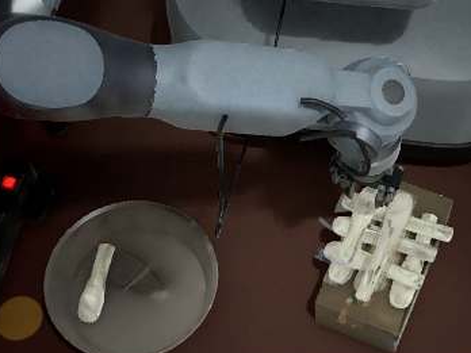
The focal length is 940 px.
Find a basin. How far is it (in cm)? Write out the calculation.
Position in the image: (159, 242)
Edges: (43, 280), (217, 280)
Span in pixels = 217 - 43 = 174 px
Actual span ≈ 25.5 cm
Depth = focal length × actual span / span in pixels = 940 × 25.5 / 174 = 137.8 cm
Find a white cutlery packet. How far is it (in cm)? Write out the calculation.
Position in the image: (88, 303)
Edges: (84, 321), (110, 245)
Span in pixels = √((110 - 84)² + (321 - 245)²) = 80 px
Actual span ≈ 12.7 cm
Depth = focal length × actual span / span in pixels = 940 × 12.7 / 80 = 149.2 cm
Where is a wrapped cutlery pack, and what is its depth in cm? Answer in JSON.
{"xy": [398, 208], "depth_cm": 133.5}
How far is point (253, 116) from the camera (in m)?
0.915
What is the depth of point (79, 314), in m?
1.394
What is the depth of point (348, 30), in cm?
130.6
